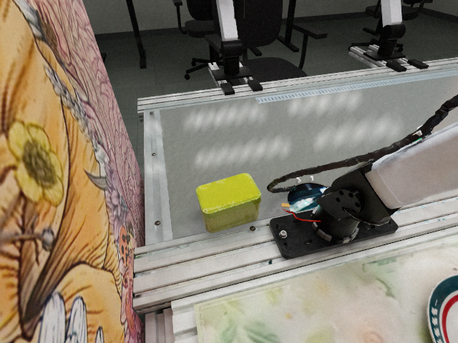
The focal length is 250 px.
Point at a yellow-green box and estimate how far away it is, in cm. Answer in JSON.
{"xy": [241, 214], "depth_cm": 40.2}
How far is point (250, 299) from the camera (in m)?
0.339
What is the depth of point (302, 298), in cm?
33.8
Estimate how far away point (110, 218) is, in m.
0.312
